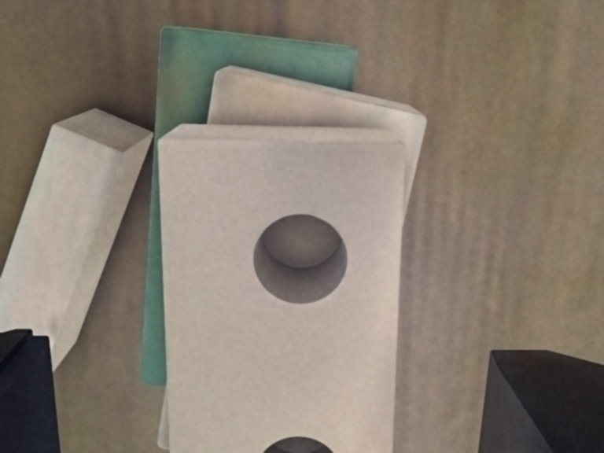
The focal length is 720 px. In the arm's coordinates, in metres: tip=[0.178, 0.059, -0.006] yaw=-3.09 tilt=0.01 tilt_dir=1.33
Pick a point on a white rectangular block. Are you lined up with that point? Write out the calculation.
White rectangular block: pixel (328, 349)
Where the gripper would land: (272, 401)
Offset right in the picture: about 0.007 m
Offset up in the picture: about 0.007 m
Picture right, in the arm's axes = (cos(yaw), sin(yaw)) = (cos(-3.09), sin(-3.09)) = (-0.999, -0.052)
Picture up, in the arm's axes = (-sin(yaw), cos(yaw)) = (0.052, -0.999)
Move = offset right * picture right + offset up * picture up = 0.007 * (-0.999, -0.052) + 0.007 * (0.052, -0.999) = (-0.007, -0.007) m
New position = tip + move = (0.178, 0.059) + (-0.007, -0.007) = (0.171, 0.052) m
Distance to move = sqrt((-0.007)^2 + (-0.007)^2) = 0.010 m
Lined up (within 0.02 m)? 0.010 < 0.02, so yes
